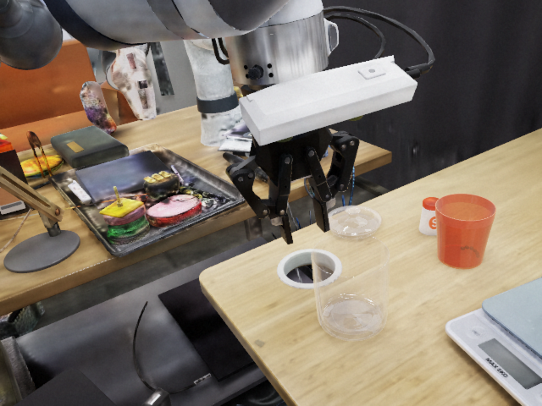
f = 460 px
> At what distance from the camera does the dark case located at (75, 154) appear?
1.33 metres
> At what distance from the camera does the orange cup located at (461, 241) appear?
0.60 metres
> At what distance from the camera does the clear cup located at (361, 282) appear?
0.48 metres
> At what distance from the camera does point (19, 333) appear?
1.66 metres
